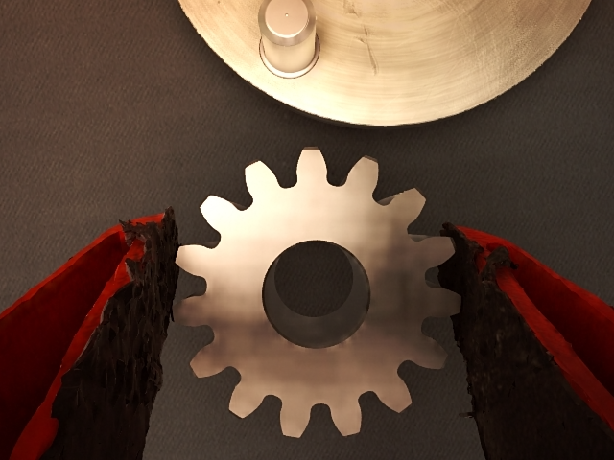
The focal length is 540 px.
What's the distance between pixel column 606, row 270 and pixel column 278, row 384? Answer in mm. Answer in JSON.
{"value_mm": 133}
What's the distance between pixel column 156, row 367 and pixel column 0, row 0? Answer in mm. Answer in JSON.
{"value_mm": 153}
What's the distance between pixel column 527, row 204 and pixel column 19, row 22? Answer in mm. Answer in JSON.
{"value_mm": 166}
